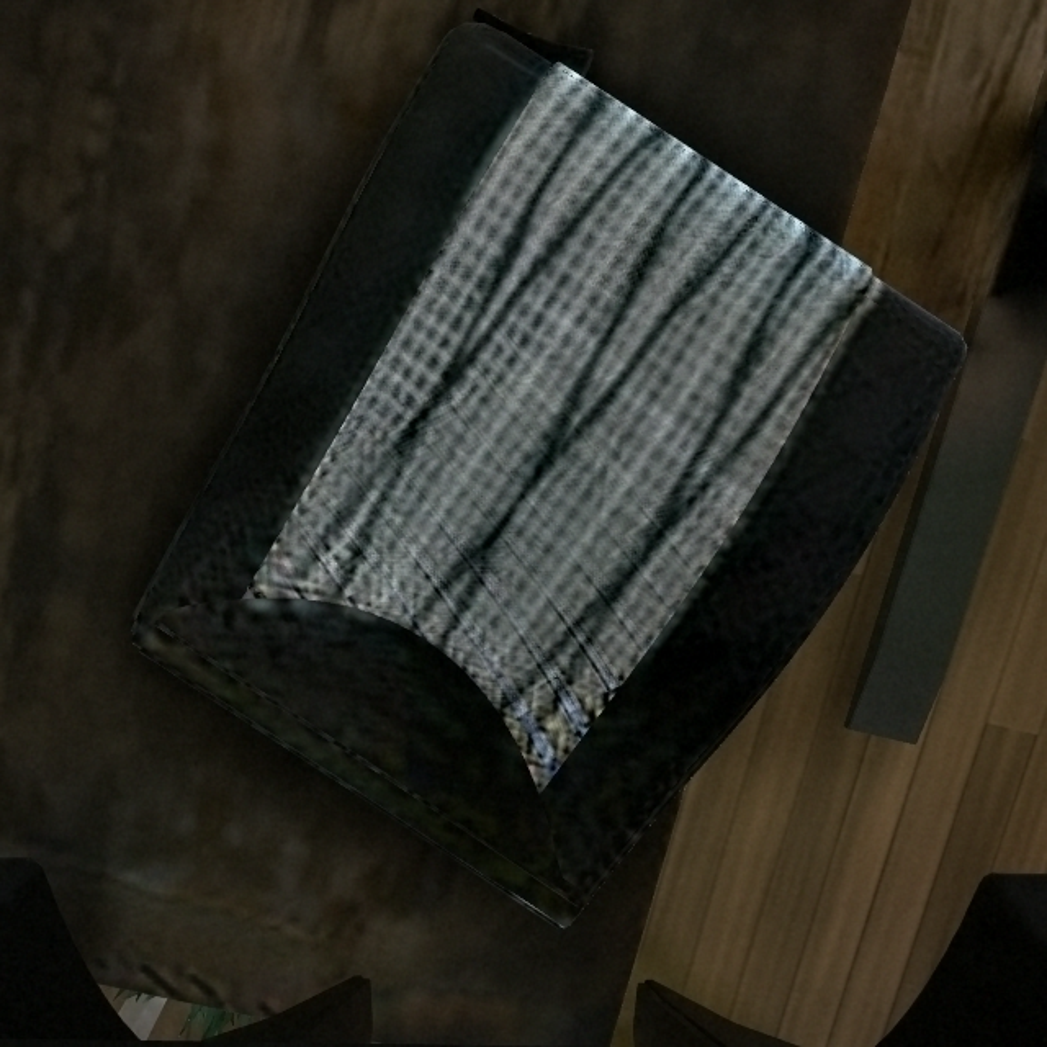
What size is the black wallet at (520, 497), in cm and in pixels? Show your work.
True span ~ 11.1 cm
Endpoints: (333, 779), (733, 176)
Apparent span = sqrt((733 - 333)**2 + (779 - 176)**2) = 724 px
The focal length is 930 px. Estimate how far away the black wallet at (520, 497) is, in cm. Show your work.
Distance from the camera = focal length * true span / apparent span = 930 * 11.1 / 724 = 14.3 cm
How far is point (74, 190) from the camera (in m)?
0.15
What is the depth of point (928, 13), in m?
0.86
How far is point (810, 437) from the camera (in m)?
0.13
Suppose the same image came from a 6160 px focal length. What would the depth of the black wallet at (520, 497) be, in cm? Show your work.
Distance from the camera = focal length * true span / apparent span = 6160 * 11.1 / 724 = 94.4 cm
